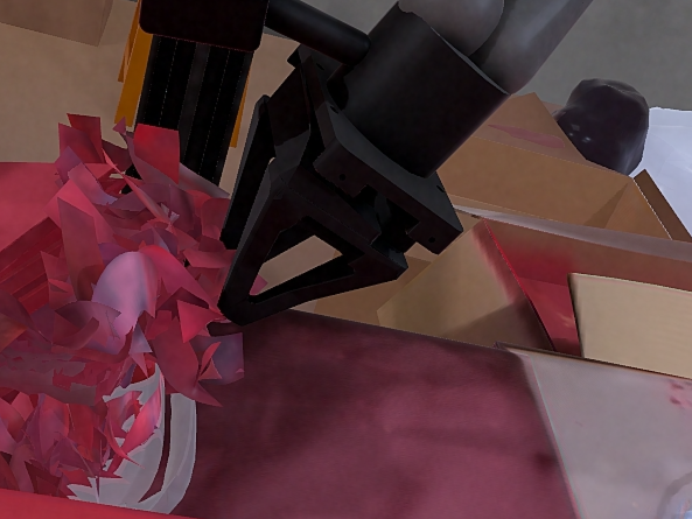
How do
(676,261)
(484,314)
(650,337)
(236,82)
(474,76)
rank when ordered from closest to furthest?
(474,76) → (650,337) → (484,314) → (236,82) → (676,261)

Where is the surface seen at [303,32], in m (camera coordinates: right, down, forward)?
(-0.015, -0.083, 0.320)

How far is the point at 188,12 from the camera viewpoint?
295 mm

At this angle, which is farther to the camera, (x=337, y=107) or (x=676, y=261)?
(x=676, y=261)

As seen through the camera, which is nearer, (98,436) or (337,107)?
(337,107)

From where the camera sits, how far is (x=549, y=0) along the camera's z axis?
332 mm

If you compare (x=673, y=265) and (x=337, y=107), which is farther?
(x=673, y=265)

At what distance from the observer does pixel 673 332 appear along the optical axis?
739 millimetres

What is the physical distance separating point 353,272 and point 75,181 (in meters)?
0.120

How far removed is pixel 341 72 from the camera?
13.31 inches

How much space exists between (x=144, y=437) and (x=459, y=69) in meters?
0.209

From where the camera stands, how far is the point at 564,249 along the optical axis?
961mm

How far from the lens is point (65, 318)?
0.978 ft

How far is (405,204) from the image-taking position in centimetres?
31.7

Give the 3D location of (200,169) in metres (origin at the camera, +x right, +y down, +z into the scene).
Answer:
(-0.157, -0.097, 0.947)

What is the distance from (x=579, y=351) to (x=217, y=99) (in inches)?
17.45

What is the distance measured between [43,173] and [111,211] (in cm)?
5.4

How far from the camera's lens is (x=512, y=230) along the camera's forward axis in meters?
0.935

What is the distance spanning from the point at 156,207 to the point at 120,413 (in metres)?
0.098

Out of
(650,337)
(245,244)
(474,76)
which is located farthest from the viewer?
(650,337)

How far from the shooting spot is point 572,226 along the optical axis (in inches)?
42.88

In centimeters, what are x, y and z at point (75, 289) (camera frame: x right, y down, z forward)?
(-9.2, 1.0, 29.9)

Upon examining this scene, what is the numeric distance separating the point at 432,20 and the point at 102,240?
0.476 ft
